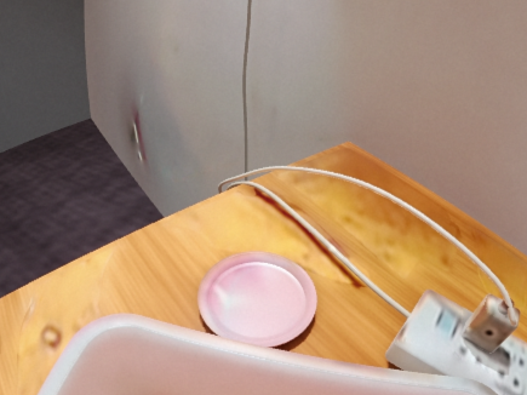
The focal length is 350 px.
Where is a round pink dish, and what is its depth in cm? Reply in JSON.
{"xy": [279, 307], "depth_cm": 30.7}
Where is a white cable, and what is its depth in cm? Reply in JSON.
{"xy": [337, 252], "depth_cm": 32.7}
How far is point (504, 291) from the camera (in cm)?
23.1
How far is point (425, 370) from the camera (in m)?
0.252
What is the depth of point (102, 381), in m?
0.194
